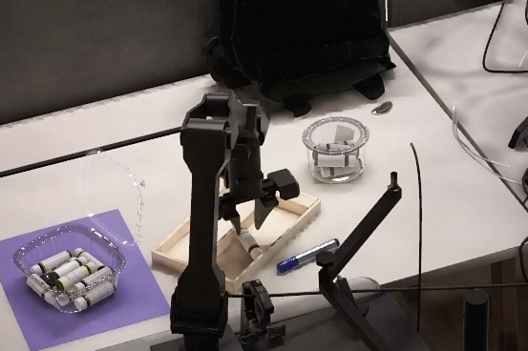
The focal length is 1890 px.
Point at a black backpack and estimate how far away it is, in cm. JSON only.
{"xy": [314, 64], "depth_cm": 372.3}
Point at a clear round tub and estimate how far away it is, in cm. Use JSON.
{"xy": [329, 166], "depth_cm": 354.4}
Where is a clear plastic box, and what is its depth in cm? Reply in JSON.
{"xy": [95, 243], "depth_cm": 337.0}
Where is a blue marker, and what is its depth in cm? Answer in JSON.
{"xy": [304, 255], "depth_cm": 337.9}
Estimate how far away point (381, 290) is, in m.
3.253
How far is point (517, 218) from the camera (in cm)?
345.0
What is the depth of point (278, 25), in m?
3.675
